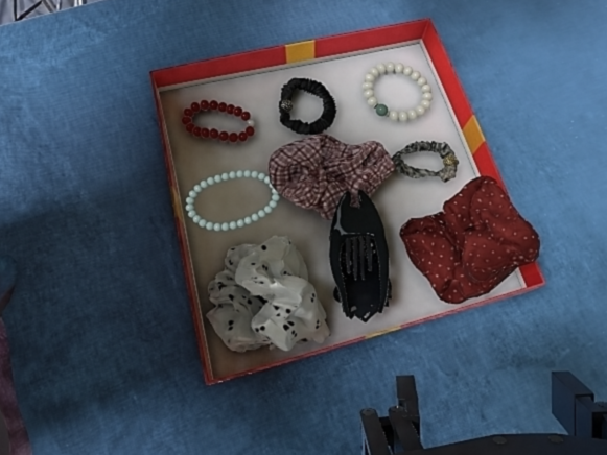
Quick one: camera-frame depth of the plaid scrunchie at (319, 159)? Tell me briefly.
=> 0.380 m.
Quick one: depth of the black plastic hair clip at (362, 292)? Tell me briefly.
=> 0.350 m.
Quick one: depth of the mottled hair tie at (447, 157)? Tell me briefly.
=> 0.399 m.
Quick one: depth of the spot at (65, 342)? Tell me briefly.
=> 0.363 m.
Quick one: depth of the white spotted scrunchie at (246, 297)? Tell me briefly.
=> 0.341 m.
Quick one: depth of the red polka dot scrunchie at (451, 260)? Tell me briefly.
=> 0.346 m.
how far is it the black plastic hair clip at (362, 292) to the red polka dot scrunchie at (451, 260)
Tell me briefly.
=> Estimated: 0.074 m.
